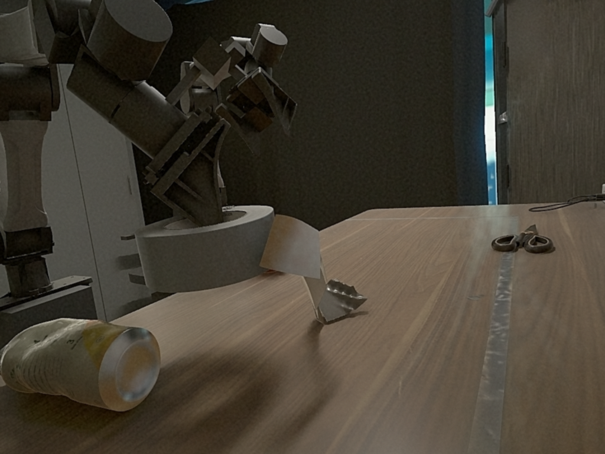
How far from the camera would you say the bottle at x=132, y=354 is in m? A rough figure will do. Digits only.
0.34
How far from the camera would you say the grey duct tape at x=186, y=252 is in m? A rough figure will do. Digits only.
0.34
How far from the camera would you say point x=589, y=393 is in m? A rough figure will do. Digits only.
0.30
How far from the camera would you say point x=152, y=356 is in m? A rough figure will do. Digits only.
0.36
